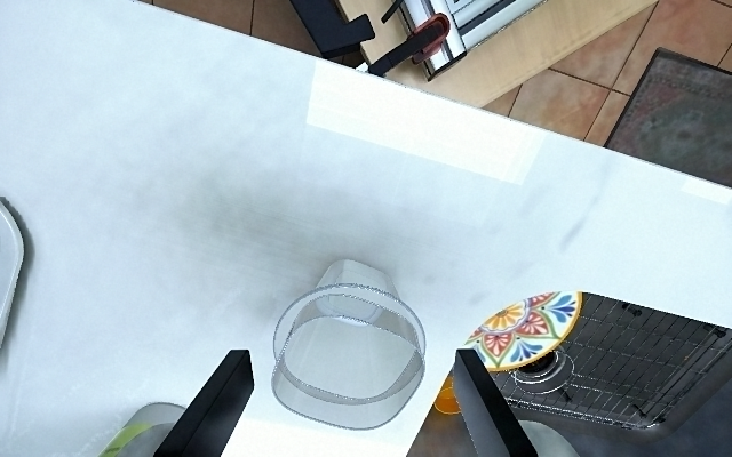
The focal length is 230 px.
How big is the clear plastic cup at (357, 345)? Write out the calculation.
Physical size ≈ 7.4 cm
Opposite edges: (291, 412), (402, 301)
Size in pixels = √((402 − 291)² + (412 − 301)²) = 157 px
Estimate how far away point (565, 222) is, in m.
0.147
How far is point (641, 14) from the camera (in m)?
0.842
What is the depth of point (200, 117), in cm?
12.8
